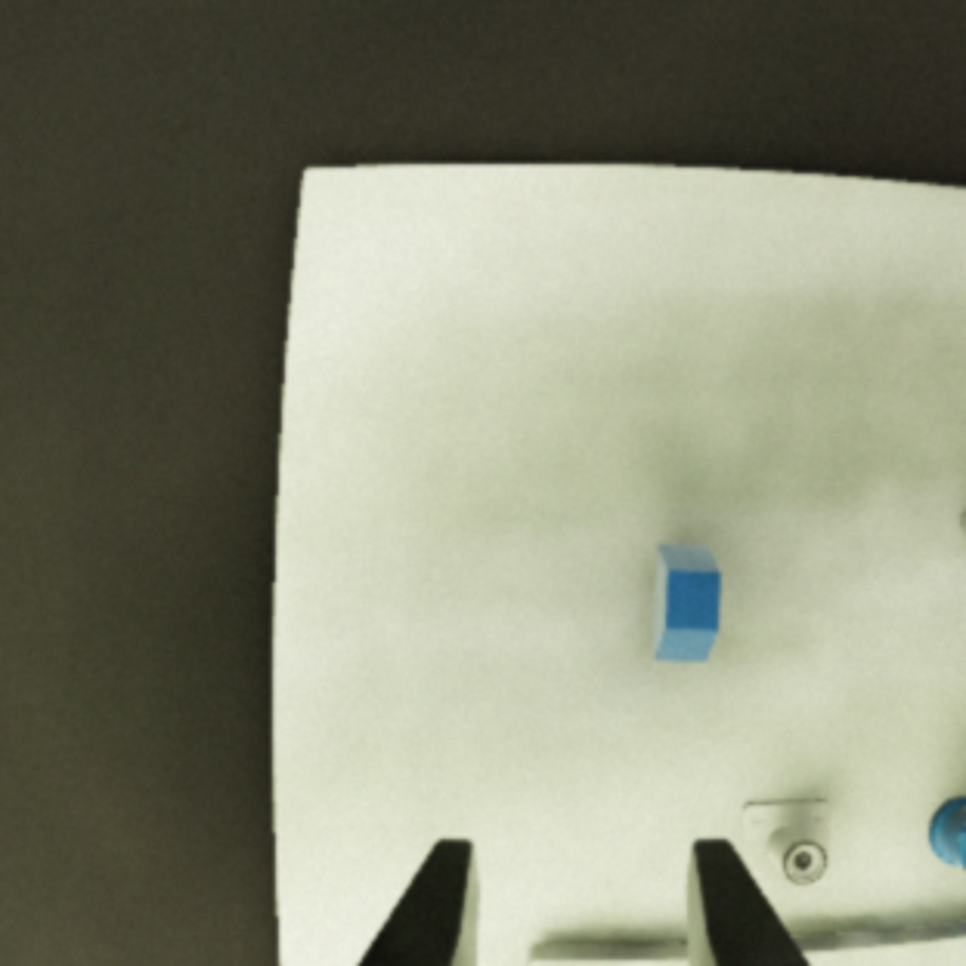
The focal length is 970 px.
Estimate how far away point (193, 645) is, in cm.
18.9
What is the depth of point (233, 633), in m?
0.189
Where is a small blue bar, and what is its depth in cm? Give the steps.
Position in the image: (695, 630)
Endpoints: (687, 544), (687, 661)
Apparent size = 661 − 544 = 117 px
Real size ≈ 2.1 cm
Distance from the camera = focal length × real size ÷ apparent size = 970 × 2.1 ÷ 117 = 17.4 cm
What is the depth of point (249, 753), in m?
0.187
